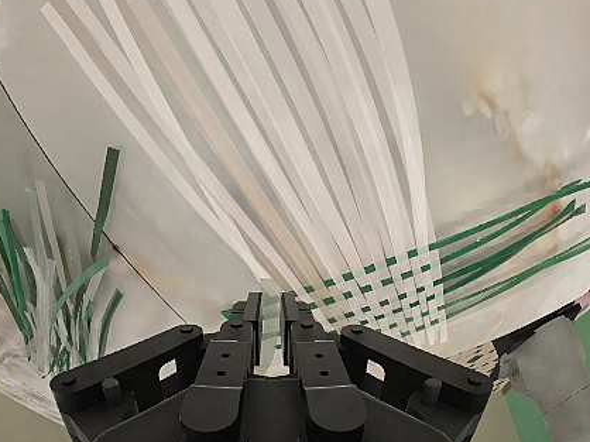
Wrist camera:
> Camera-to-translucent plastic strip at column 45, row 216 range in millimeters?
193
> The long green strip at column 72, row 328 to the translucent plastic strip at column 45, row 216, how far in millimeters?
154
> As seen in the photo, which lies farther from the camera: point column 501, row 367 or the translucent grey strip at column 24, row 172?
point column 501, row 367
